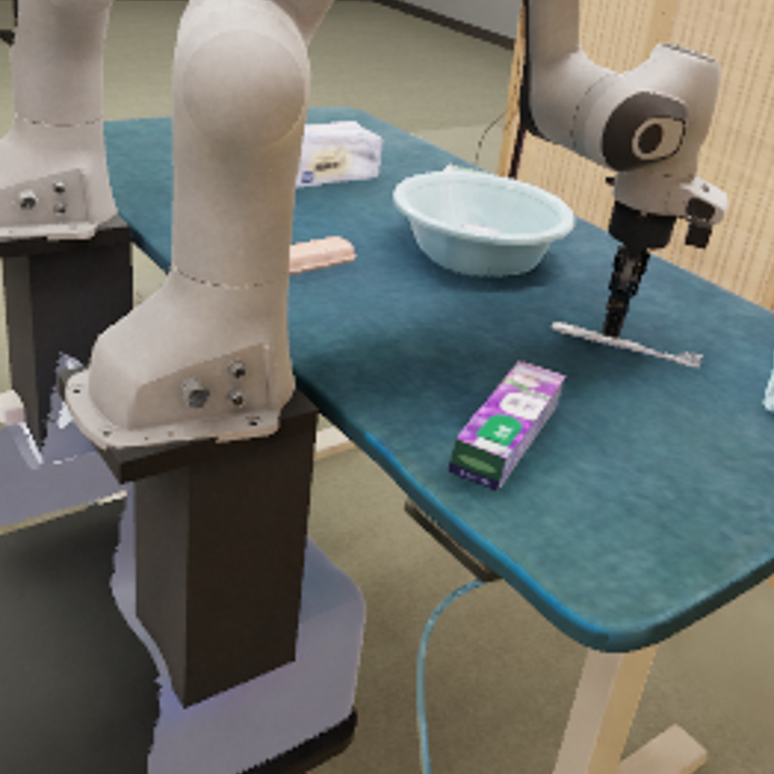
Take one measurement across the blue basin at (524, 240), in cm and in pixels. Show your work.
Actual span: about 21.9 cm
Edge pixels: (408, 216), (566, 234)
Span in pixels = sqrt((566 - 408)^2 + (234 - 216)^2) = 159 px
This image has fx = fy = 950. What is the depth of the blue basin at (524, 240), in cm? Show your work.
Depth = focal length * actual span / span in pixels = 950 * 21.9 / 159 = 130.8 cm
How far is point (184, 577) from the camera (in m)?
0.969
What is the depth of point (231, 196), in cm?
81.5
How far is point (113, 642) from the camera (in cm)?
138.7
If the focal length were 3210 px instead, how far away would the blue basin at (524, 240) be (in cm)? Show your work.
Depth = focal length * actual span / span in pixels = 3210 * 21.9 / 159 = 442.1 cm
